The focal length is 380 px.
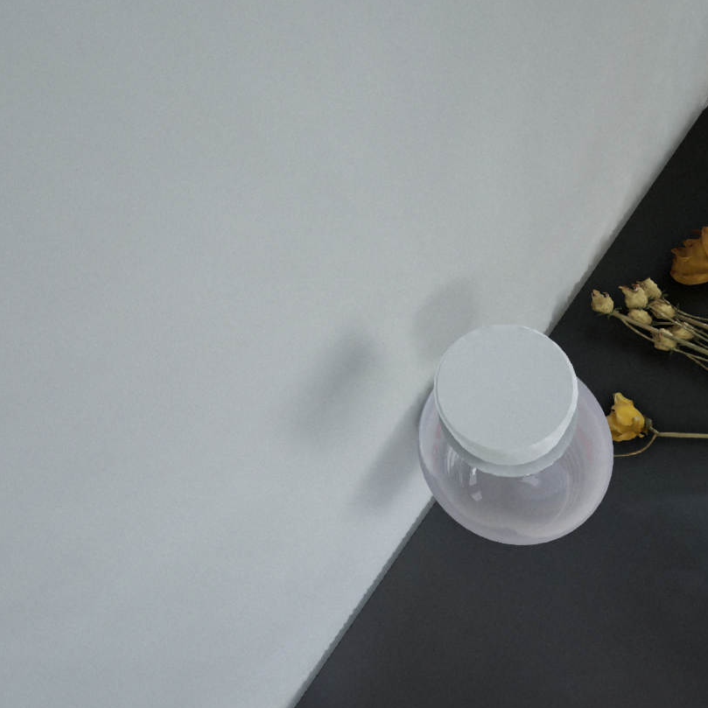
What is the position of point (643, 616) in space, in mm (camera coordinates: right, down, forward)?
(168, 151, 207)

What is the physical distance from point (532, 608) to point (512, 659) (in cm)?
3.0

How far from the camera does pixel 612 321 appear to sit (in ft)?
0.894

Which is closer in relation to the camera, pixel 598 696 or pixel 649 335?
pixel 598 696

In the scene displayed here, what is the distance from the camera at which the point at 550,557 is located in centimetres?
23.5

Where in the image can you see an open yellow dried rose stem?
(627, 417)

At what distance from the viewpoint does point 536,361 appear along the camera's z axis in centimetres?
7.3

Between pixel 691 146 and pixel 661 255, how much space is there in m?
0.115

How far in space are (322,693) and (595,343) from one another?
30.5 cm

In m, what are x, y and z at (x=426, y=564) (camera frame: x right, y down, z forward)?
(0.052, 0.144, 0.262)

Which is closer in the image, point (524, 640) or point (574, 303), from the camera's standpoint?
point (524, 640)

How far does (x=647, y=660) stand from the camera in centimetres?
20.0

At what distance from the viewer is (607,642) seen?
21.0cm

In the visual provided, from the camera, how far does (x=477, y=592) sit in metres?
0.244

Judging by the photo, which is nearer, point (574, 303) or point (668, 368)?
point (668, 368)

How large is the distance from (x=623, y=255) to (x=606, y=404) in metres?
0.126

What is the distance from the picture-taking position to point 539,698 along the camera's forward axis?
213 millimetres

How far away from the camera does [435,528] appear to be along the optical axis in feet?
0.879

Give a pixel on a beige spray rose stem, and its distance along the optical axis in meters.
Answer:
(648, 287), 0.254 meters
